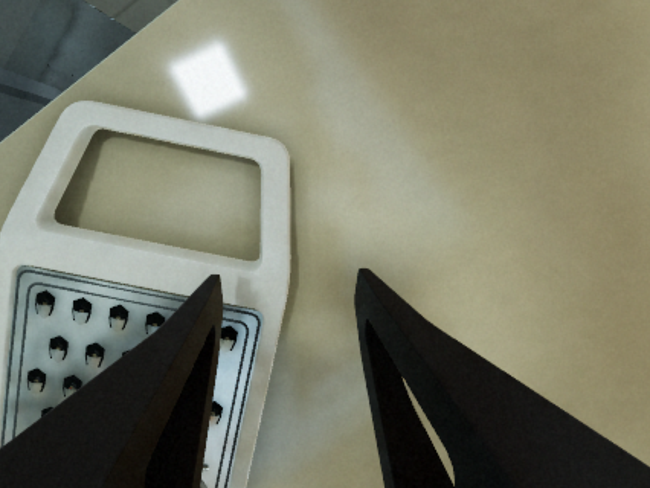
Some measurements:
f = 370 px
Input: Please tell me whether pixel (193,310) or pixel (6,25) is farther from the camera.
[a] pixel (6,25)
[b] pixel (193,310)
Output: [a] pixel (6,25)
Input: Which is nearer to the camera, would you say: pixel (395,481) or pixel (63,339)?
[a] pixel (395,481)
[b] pixel (63,339)
Output: [a] pixel (395,481)
Input: how far pixel (395,481) from pixel (269,199)
[a] 0.03 m
[b] 0.09 m
[c] 0.05 m
Output: [b] 0.09 m
Input: Which of pixel (269,199) or pixel (191,395) is the shorter distance from the camera?
[a] pixel (191,395)
[b] pixel (269,199)
Output: [a] pixel (191,395)
